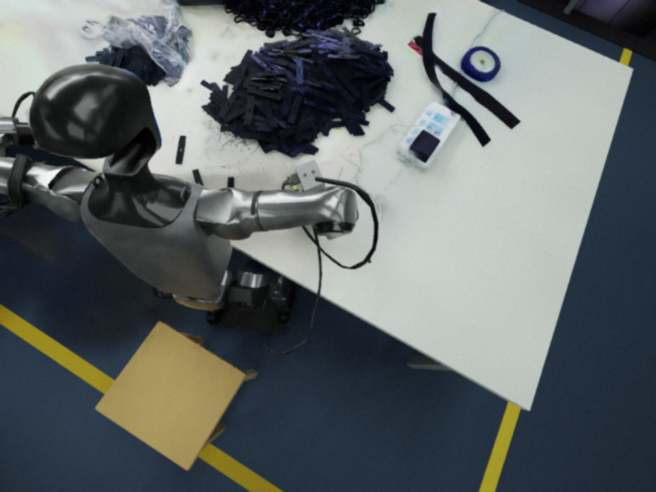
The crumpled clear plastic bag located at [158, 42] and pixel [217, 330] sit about 112.3 cm from each other.
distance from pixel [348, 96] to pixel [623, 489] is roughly 196.2 cm
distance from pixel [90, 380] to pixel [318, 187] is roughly 139.5 cm
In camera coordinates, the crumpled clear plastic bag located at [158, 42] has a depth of 95.3 cm.
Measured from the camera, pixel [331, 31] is 106.6 cm away.
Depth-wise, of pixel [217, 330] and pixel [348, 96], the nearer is pixel [348, 96].
